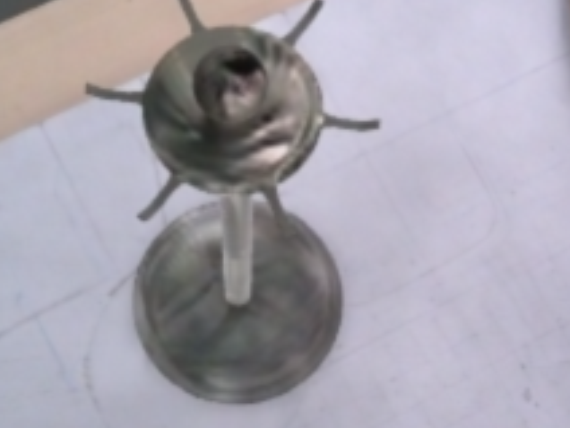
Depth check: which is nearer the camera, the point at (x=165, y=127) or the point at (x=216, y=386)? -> the point at (x=165, y=127)
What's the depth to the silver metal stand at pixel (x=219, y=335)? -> 1.027m
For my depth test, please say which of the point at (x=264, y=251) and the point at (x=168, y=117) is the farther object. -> the point at (x=264, y=251)
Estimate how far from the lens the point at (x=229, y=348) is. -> 1.026m
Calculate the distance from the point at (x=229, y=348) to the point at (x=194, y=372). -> 0.030m
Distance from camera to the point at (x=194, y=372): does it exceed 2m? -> no
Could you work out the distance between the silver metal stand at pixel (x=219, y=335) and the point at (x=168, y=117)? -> 0.375m
